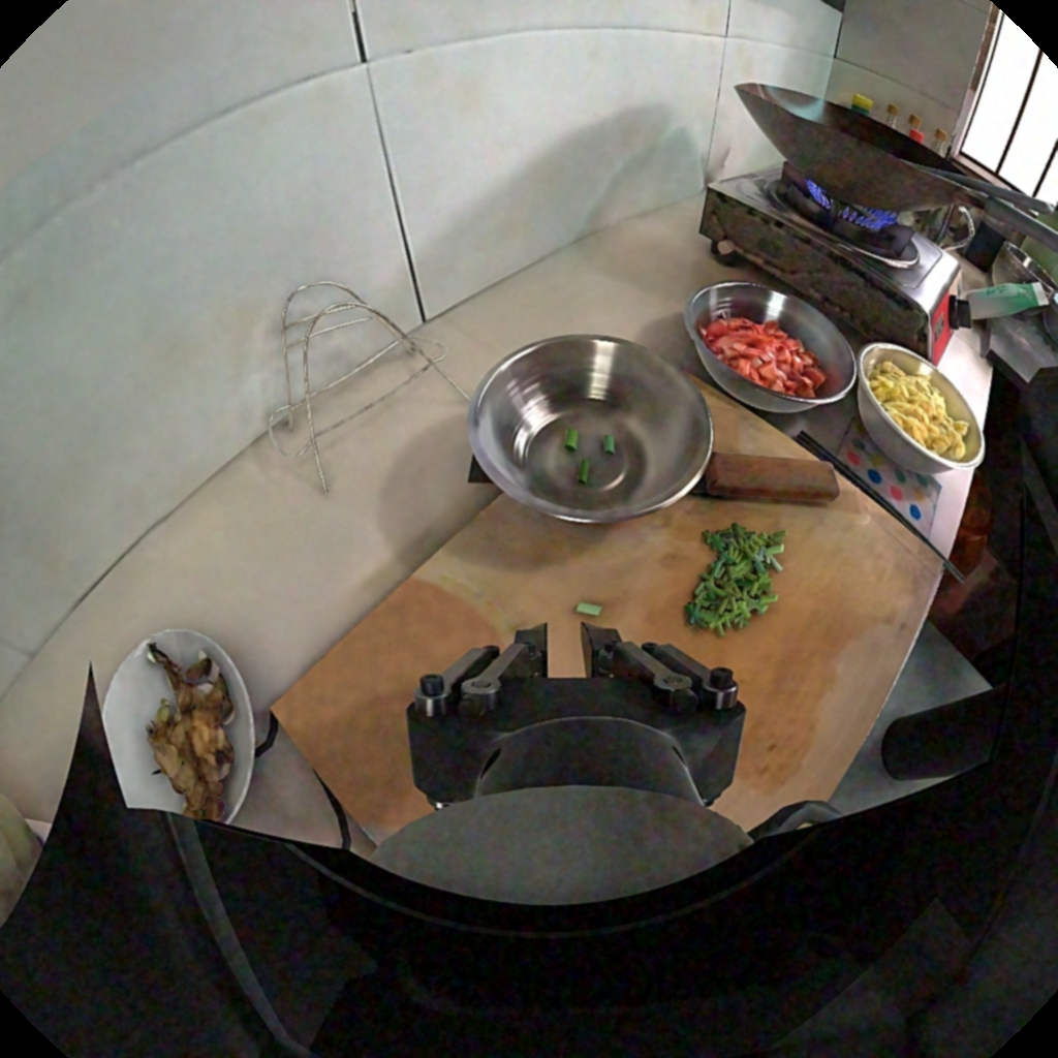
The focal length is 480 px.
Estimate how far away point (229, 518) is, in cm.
39.0
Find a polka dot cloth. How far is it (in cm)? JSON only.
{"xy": [913, 487], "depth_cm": 37.2}
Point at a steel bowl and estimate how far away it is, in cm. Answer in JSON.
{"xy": [642, 424], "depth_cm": 36.7}
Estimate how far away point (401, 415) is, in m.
0.435
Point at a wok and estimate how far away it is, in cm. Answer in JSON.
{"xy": [802, 126], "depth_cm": 31.2}
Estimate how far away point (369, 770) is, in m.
0.262
